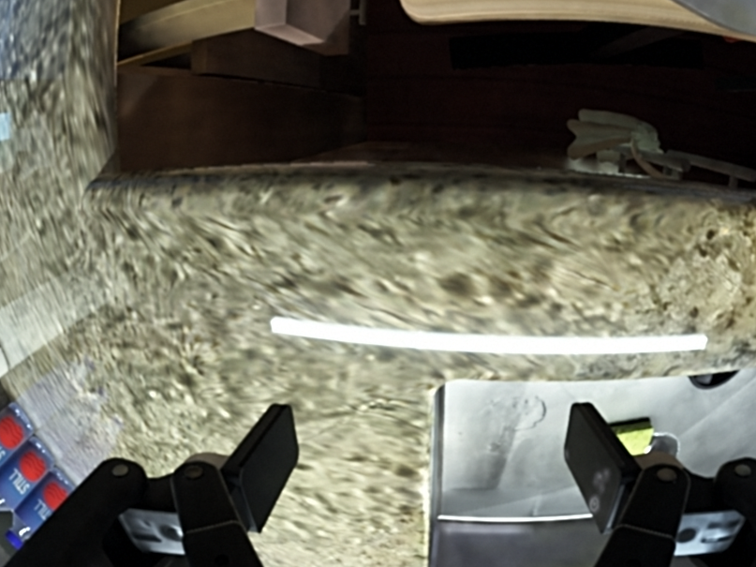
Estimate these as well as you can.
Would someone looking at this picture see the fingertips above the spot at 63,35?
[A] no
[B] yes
A
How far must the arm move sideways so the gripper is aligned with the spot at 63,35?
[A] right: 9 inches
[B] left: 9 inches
B
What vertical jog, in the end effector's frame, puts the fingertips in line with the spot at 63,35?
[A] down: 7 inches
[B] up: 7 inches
B
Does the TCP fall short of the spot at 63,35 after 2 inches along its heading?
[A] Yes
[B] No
B
